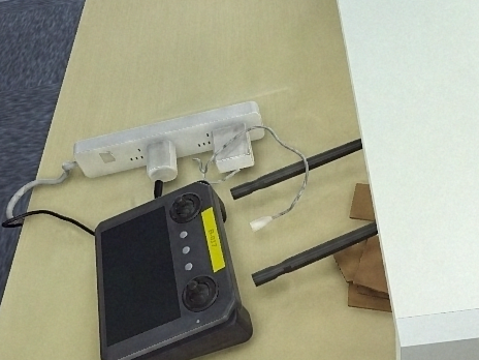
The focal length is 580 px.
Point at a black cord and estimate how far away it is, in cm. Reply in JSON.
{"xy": [35, 212], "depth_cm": 71.5}
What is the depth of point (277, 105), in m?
0.780
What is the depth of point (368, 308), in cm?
57.7
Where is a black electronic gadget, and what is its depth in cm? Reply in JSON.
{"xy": [168, 249], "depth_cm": 59.7}
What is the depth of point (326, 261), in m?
0.620
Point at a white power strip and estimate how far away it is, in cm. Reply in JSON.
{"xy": [167, 145], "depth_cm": 71.0}
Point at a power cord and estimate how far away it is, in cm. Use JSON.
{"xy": [69, 166], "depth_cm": 71.9}
